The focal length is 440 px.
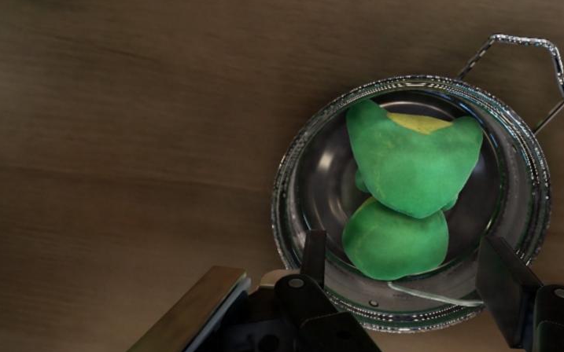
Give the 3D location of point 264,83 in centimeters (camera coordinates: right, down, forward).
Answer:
(-0.6, -3.6, 17.7)

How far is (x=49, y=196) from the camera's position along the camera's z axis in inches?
8.07

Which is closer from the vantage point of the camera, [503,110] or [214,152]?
[503,110]

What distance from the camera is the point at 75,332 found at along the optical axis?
8.96 inches

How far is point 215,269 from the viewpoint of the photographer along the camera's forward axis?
11.8 cm

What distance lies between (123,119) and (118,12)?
41mm

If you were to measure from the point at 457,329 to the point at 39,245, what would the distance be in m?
0.198

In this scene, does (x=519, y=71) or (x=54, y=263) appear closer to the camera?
(x=519, y=71)

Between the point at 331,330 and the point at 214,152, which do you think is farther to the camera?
the point at 214,152

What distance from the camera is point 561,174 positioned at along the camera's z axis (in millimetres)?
173

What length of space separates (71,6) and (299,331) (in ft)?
0.496

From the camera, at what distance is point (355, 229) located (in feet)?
0.538

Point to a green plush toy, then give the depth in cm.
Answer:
(408, 214), 15.3 cm

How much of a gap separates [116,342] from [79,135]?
0.344 ft

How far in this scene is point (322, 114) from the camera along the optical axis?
148 mm

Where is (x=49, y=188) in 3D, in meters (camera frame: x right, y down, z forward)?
(-0.101, 0.006, 0.204)

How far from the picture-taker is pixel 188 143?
7.45 inches

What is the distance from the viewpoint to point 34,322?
0.749 ft
